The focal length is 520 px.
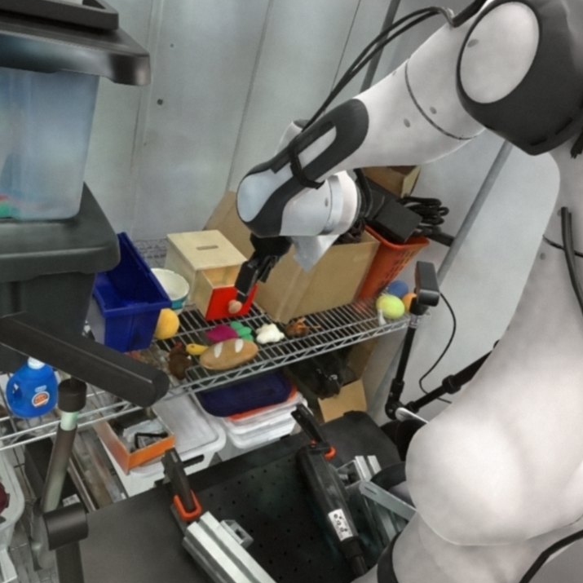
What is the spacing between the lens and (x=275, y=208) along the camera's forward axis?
0.669m

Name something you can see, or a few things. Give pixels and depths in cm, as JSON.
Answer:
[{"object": "blue detergent bottle", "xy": [30, 402], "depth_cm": 82.5}, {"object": "yellow-green ball", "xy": [391, 308], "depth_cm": 139.8}, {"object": "lidded tote", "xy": [44, 54], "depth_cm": 60.9}, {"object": "toy bread loaf", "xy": [223, 356], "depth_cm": 104.5}]

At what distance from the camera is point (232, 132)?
210.7 cm

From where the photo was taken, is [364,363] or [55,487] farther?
[364,363]

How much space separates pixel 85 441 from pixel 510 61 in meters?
1.478

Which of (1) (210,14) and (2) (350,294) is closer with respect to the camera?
(2) (350,294)

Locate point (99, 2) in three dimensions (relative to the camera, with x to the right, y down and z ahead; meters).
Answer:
(-0.274, -0.412, 0.733)

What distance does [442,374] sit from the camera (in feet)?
5.203

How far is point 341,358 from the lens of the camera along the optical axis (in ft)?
5.899

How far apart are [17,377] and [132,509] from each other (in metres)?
0.278

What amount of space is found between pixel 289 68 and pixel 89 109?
128.5cm

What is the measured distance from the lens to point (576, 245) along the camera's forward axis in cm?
37.3

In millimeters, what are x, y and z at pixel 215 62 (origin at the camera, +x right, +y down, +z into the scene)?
(-276, -834, 1877)

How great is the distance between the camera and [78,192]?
0.798 metres

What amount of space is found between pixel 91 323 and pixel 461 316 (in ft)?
3.318

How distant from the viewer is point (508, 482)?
0.375 metres

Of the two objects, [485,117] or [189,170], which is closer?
[485,117]

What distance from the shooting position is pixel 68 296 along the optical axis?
848 mm
